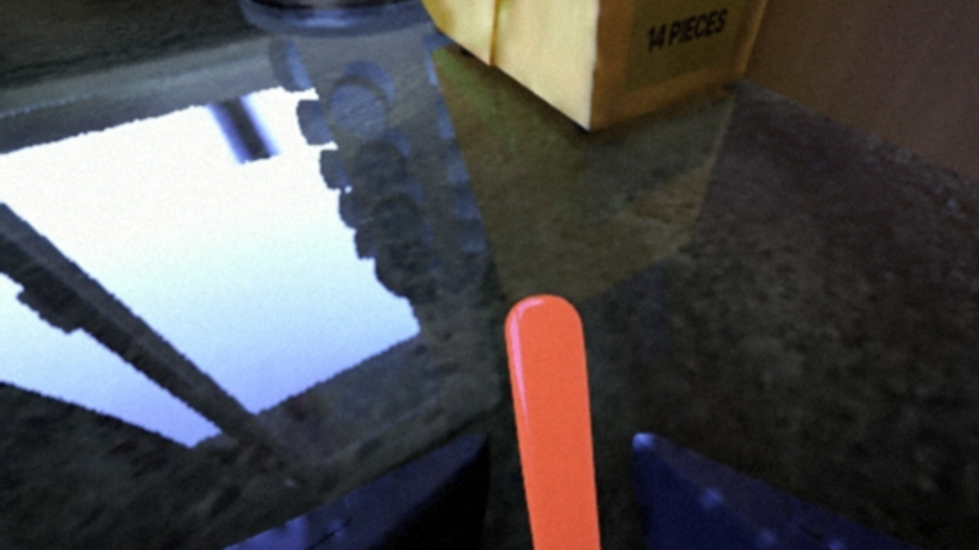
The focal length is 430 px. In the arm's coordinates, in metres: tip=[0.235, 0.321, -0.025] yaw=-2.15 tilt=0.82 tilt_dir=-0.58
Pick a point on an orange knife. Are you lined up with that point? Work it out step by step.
Orange knife: at (535, 356)
Where the gripper would land, going straight down: (560, 482)
Error right in the picture ~ -0.007 m
Error up in the picture ~ 0.034 m
Picture right, in the arm's axes = (cos(yaw), sin(yaw)) = (cos(-2.15), sin(-2.15)) = (-0.547, -0.837)
Picture up, in the arm's axes = (-sin(yaw), cos(yaw)) = (0.837, -0.547)
Move = error right * picture right + error up * picture up = -0.007 * (-0.547, -0.837) + 0.034 * (0.837, -0.547) = (0.032, -0.013) m
New position = tip + move = (0.235, 0.321) + (0.032, -0.013) = (0.267, 0.308) m
Length of the move = sqrt(0.032**2 + (-0.013)**2) = 0.035 m
Lined up (within 0.02 m)? 0.035 >= 0.02, so no
